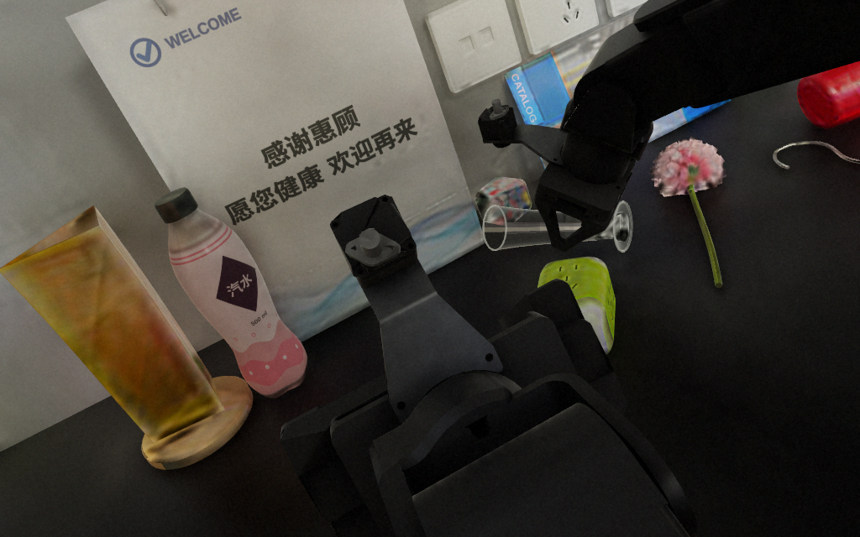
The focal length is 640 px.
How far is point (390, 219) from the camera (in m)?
0.239
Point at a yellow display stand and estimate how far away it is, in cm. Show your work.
Position in the image: (179, 422)
Edges: (50, 234), (218, 449)
Size in the image = √((218 − 50)² + (449 − 234)²) = 273 px
Actual size ≈ 22.7 cm
Depth = focal length × actual size ÷ size in the image = 640 × 22.7 ÷ 273 = 53.2 cm
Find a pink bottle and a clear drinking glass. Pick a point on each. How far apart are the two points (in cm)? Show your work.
Pink bottle: at (257, 336), depth ≈ 57.0 cm
Clear drinking glass: at (512, 222), depth ≈ 63.8 cm
Difference across the image ≈ 25.8 cm
Depth difference = 63.8 − 57.0 = 6.8 cm
Straight-line distance = √(difference across the image² + depth difference²) = √(25.8² + 6.8²) = 26.7 cm
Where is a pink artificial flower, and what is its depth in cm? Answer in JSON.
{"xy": [677, 176], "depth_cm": 64.1}
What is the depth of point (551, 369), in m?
0.268
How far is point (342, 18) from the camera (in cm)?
54.5
